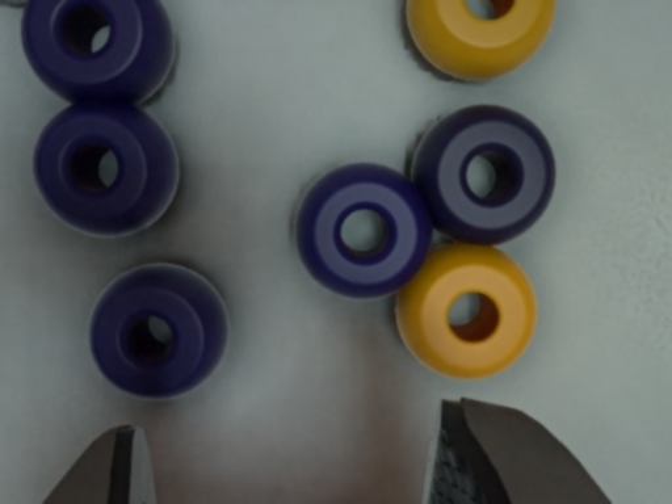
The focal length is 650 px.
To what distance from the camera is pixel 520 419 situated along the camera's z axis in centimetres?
6.9

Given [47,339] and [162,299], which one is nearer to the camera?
[162,299]

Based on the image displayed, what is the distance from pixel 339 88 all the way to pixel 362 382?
7.0 cm

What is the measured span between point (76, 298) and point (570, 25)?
0.133 metres

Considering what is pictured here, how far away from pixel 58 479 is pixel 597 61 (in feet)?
0.537

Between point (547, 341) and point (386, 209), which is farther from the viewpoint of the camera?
point (547, 341)

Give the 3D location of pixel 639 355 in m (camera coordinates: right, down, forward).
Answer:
(0.073, 0.025, 0.157)

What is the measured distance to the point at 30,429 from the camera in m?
0.158

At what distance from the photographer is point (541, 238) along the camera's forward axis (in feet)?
0.506

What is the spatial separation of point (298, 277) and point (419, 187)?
3.7 centimetres

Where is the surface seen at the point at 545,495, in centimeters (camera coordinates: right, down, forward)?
(2.0, 2.3, 6.1)

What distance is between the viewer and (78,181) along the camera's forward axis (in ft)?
0.448

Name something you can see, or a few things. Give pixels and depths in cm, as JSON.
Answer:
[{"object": "yellow-orange bead", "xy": [513, 299], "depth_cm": 13.6}, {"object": "dark purple bead", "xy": [452, 210], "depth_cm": 13.4}]

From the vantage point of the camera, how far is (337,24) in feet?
0.492

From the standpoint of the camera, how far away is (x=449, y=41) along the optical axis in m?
0.133

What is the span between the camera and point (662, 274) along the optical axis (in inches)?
6.10

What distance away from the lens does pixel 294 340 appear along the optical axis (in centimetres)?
15.6

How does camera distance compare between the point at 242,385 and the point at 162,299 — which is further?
the point at 242,385
